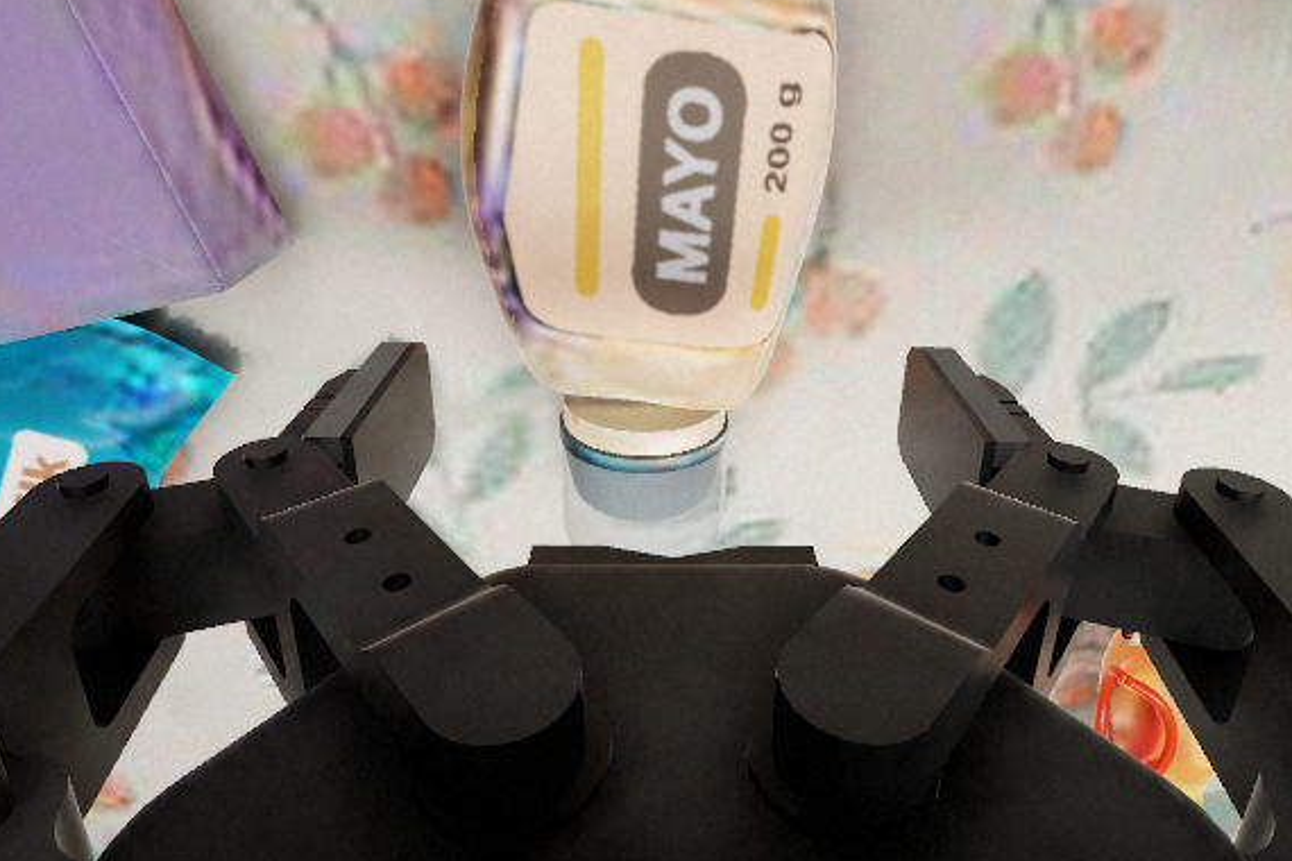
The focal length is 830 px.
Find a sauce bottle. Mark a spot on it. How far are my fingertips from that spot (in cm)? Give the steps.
Where the fingertips would meet: at (668, 379), depth ≈ 15.6 cm
Sauce bottle: at (663, 288), depth ≈ 18.0 cm
Forward = object depth - fingertip depth = 18.0 - 15.6 = 2.4 cm
Right of the fingertips ≈ -0.1 cm
Down from the fingertips ≈ -1.8 cm
Distance = √(forward² + right² + down²) = √(2.4² + (-0.1)² + (-1.8)²) = 3.0 cm
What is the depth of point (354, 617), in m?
0.07
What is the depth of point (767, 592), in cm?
8.3
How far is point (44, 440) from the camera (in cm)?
20.6
